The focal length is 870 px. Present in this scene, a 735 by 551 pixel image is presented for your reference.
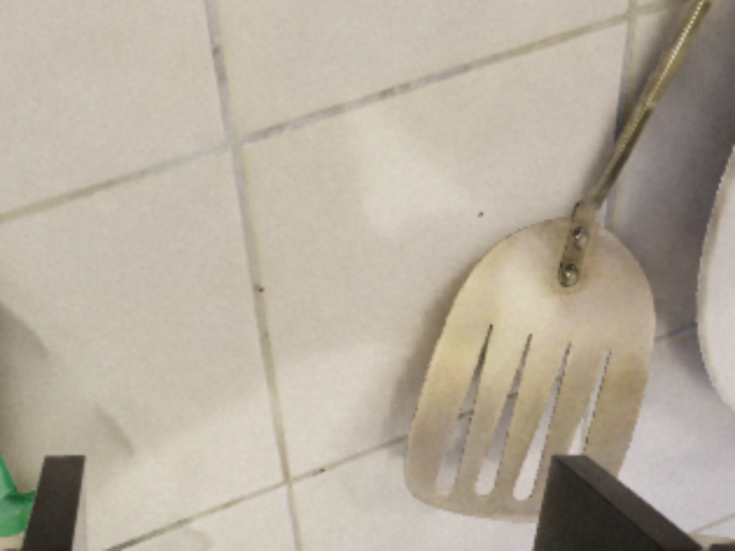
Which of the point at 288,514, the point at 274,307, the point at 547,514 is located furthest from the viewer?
the point at 288,514

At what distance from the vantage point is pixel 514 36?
245mm

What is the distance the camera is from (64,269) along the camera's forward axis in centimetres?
20.6

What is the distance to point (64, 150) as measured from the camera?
19.6 cm

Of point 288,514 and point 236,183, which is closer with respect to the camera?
point 236,183

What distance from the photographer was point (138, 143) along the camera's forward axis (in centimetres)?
20.5

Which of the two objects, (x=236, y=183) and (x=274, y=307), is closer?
(x=236, y=183)

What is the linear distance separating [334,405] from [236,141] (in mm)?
90

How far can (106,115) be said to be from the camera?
198 millimetres

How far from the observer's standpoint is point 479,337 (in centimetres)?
26.7

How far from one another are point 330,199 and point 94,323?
0.069 metres

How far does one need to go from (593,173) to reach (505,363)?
0.192 ft

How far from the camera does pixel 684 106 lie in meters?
0.284

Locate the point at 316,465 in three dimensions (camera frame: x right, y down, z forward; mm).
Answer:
(-16, 60, 275)

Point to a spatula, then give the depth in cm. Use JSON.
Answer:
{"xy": [549, 271], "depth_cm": 27.5}

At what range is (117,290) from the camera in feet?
0.709

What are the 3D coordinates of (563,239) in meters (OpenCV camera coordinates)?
(0.054, -0.008, 0.277)

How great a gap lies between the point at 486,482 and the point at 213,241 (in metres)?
0.148
